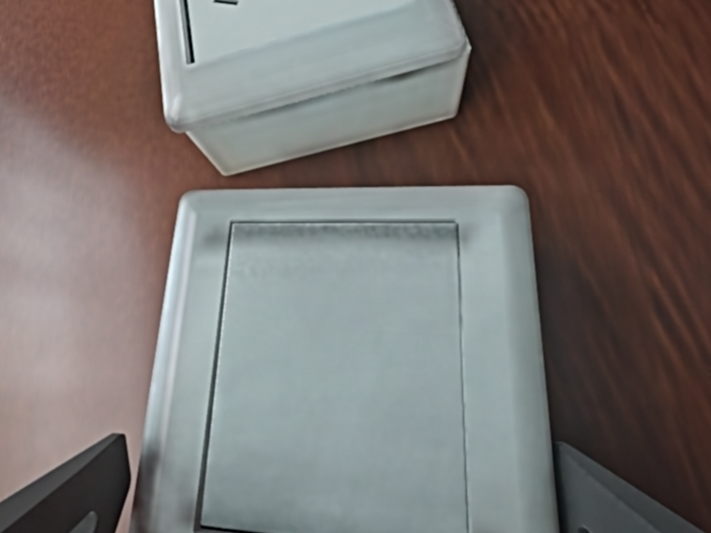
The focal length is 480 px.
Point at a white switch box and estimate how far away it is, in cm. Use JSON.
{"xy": [338, 361], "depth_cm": 10.2}
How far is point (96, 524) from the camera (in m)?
0.09
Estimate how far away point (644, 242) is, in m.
0.14
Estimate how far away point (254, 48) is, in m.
0.14
